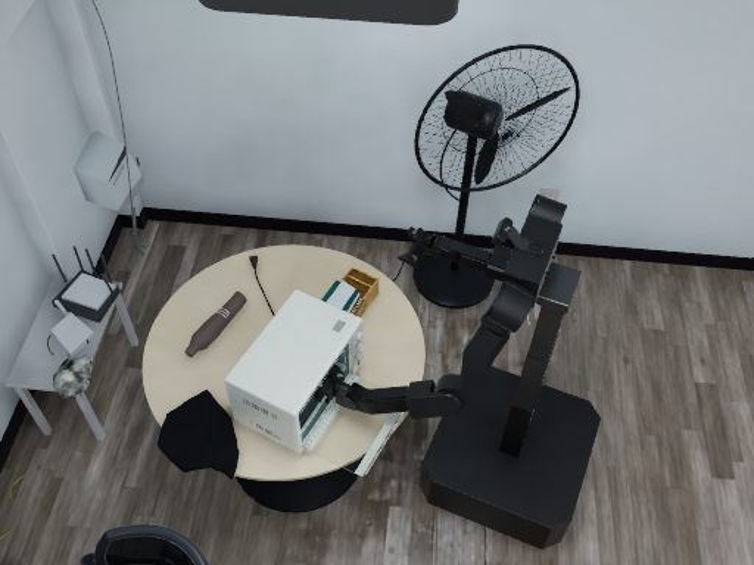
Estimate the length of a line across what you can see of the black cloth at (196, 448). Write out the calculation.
True size ≈ 23.2 cm
Endpoints: (176, 466), (231, 419)
Apparent size = sqrt((231 - 176)^2 + (466 - 419)^2) = 72 px
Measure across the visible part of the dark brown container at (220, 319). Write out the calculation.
True size ≈ 30.7 cm
Endpoints: (186, 354), (244, 296)
Apparent size = sqrt((244 - 186)^2 + (354 - 296)^2) = 82 px
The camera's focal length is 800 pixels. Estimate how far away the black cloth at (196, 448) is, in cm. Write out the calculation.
Distance = focal length * true size / apparent size = 800 * 23.2 / 72 = 257.8 cm
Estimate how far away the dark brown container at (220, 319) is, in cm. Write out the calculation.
Distance = focal length * true size / apparent size = 800 * 30.7 / 82 = 299.5 cm
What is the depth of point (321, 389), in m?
2.589
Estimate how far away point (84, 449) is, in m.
3.443
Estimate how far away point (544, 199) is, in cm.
252.5
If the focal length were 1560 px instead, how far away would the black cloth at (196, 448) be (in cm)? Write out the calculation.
Distance = focal length * true size / apparent size = 1560 * 23.2 / 72 = 502.7 cm
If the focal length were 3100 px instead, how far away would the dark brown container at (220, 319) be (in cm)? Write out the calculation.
Distance = focal length * true size / apparent size = 3100 * 30.7 / 82 = 1160.6 cm
